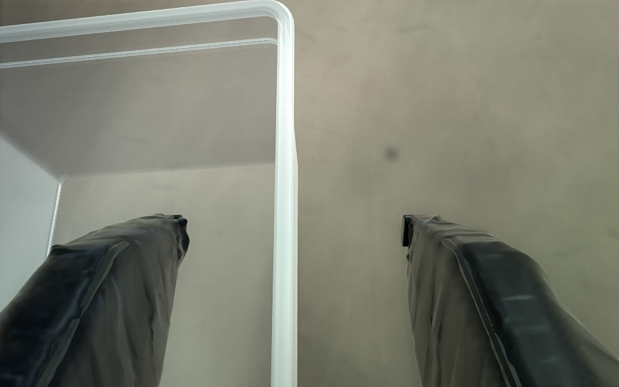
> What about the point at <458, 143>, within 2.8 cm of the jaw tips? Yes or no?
No
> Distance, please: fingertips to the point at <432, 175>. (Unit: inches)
Approx. 1.8 in
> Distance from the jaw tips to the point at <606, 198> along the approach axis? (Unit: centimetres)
Approx. 2.3 cm
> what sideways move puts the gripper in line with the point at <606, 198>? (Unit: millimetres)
66 mm right
